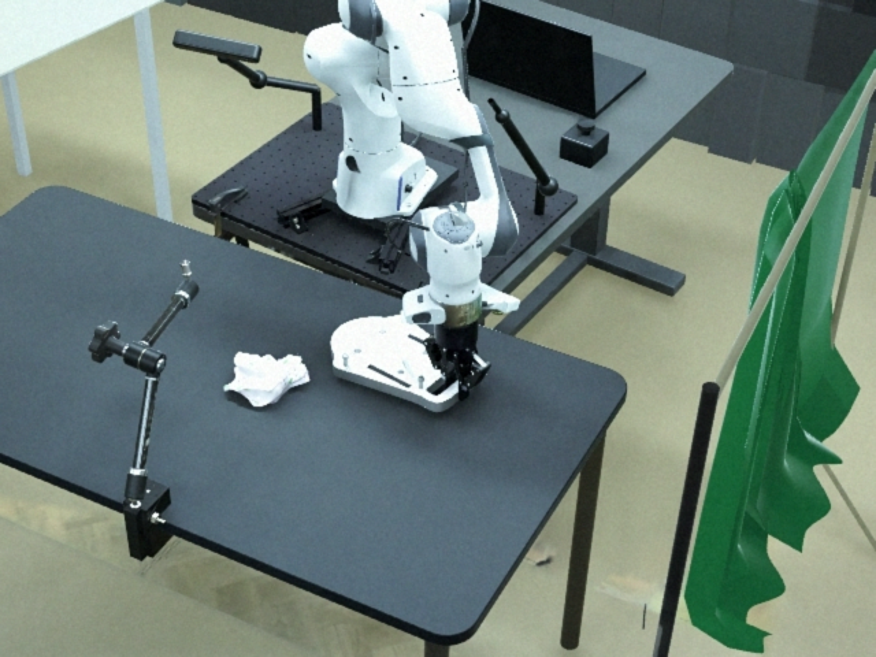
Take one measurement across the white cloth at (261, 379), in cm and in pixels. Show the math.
Actual size ≈ 12.1 cm
Endpoints: (235, 378), (304, 382)
Apparent size = √((304 − 235)² + (382 − 378)²) = 69 px
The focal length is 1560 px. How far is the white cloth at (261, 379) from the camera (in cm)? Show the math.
Depth = focal length × actual size / apparent size = 1560 × 12.1 / 69 = 273.6 cm
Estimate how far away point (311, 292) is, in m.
2.953
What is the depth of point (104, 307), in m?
2.904
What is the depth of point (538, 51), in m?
3.425
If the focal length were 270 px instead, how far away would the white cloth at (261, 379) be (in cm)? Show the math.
Depth = focal length × actual size / apparent size = 270 × 12.1 / 69 = 47.3 cm
